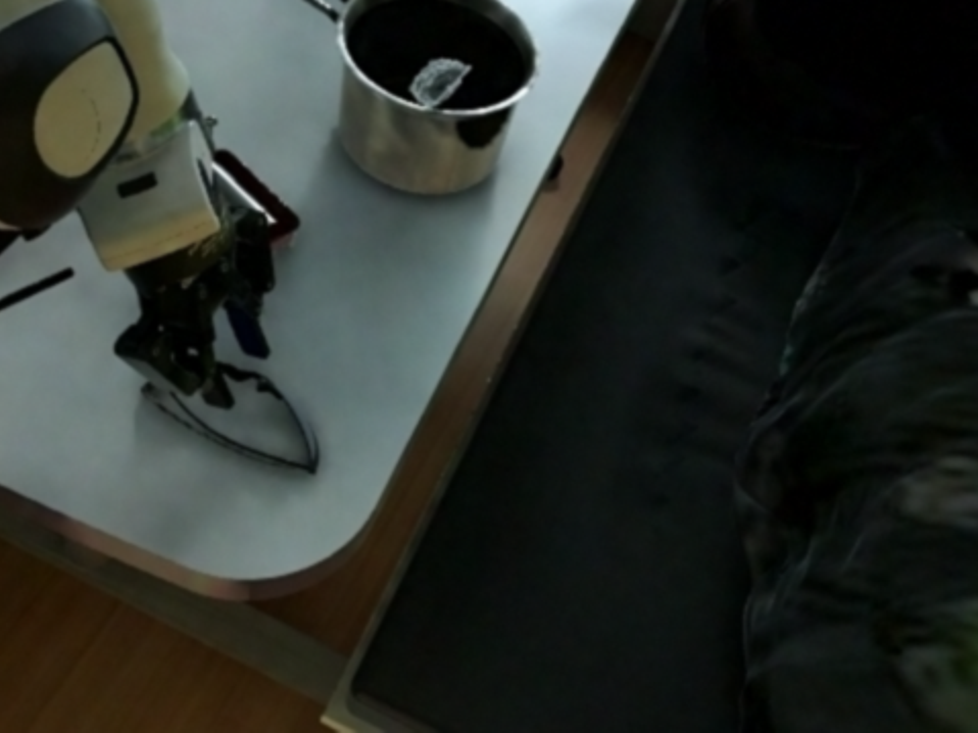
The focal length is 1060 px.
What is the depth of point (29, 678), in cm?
133.4
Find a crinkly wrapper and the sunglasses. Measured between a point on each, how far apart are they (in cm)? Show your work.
Crinkly wrapper: pixel (435, 82), depth ≈ 81.2 cm
Sunglasses: pixel (268, 384), depth ≈ 73.0 cm
Offset across the image ≈ 25.7 cm
Depth offset = 81.2 − 73.0 = 8.2 cm
Total distance = √(offset across the image² + depth offset²) = √(25.7² + 8.2²) = 27.0 cm
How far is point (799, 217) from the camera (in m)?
1.295
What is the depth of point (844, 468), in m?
0.929
